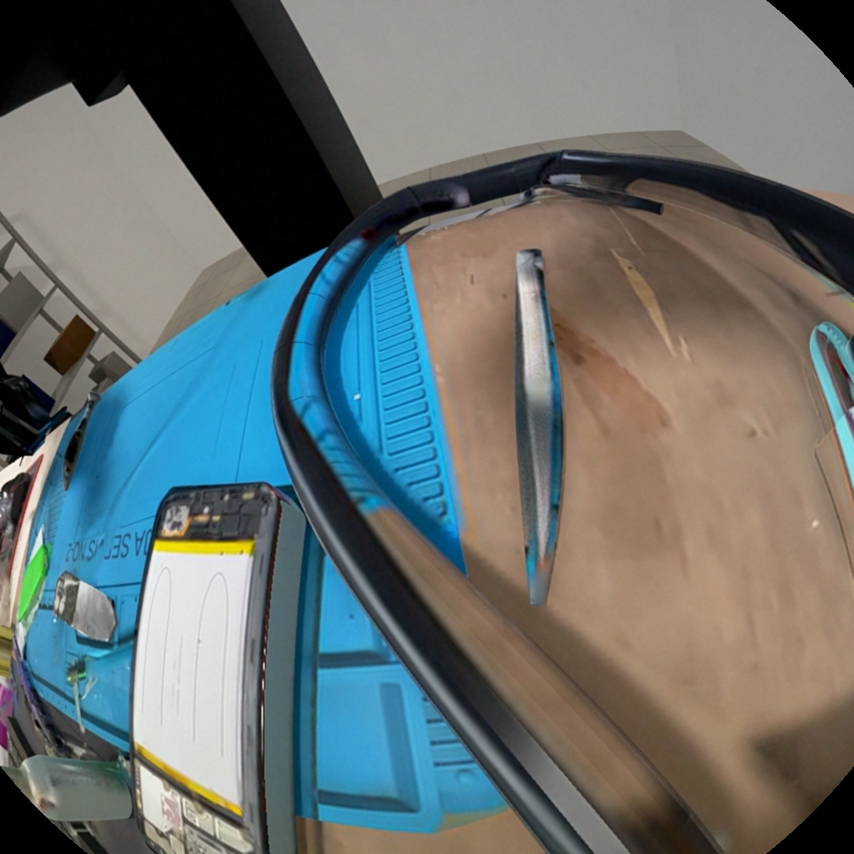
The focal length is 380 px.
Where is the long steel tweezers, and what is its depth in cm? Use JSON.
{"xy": [539, 498], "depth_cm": 9.8}
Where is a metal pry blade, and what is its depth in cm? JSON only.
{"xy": [99, 612], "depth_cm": 13.3}
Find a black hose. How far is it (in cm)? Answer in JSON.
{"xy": [595, 797], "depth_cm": 3.1}
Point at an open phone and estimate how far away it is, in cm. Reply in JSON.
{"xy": [241, 666], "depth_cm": 8.6}
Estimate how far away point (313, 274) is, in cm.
17.1
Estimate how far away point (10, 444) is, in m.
0.149
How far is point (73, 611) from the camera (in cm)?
14.1
